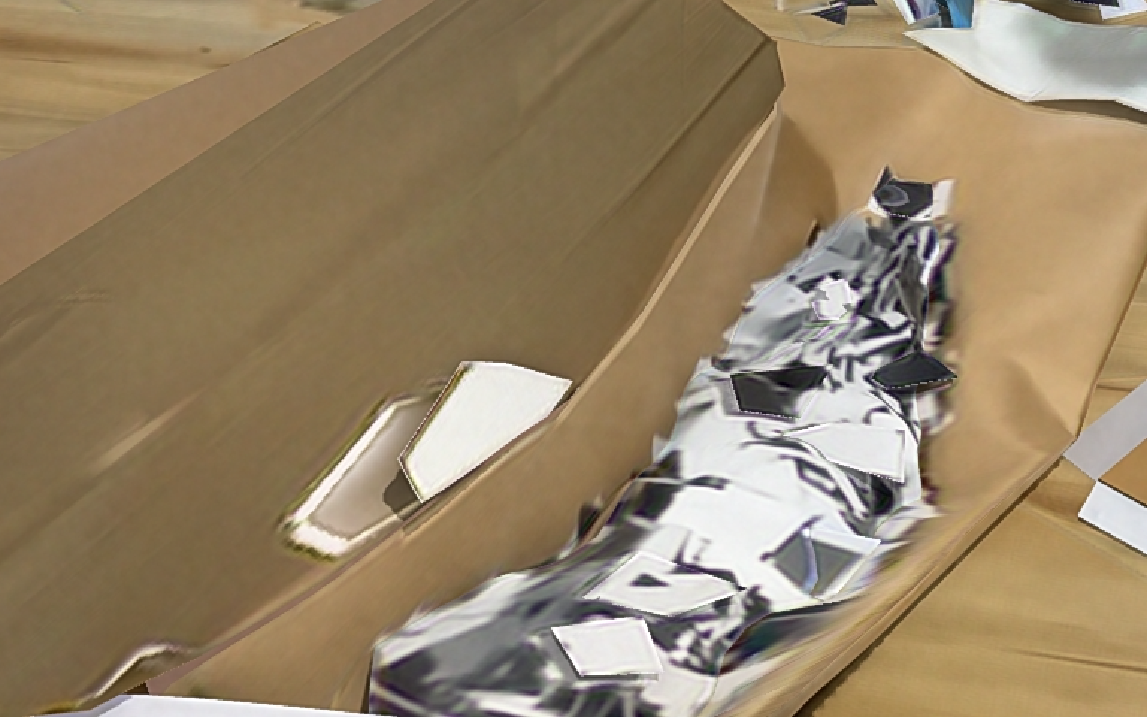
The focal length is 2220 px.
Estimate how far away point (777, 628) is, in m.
0.793
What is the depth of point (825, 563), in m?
0.829
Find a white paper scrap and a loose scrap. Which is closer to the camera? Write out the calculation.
White paper scrap: pixel (469, 401), depth ≈ 77.9 cm
Loose scrap: pixel (928, 368), depth ≈ 91.3 cm
Compare the depths: 77.9 < 91.3
Closer to the camera: white paper scrap
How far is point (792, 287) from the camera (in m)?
0.948
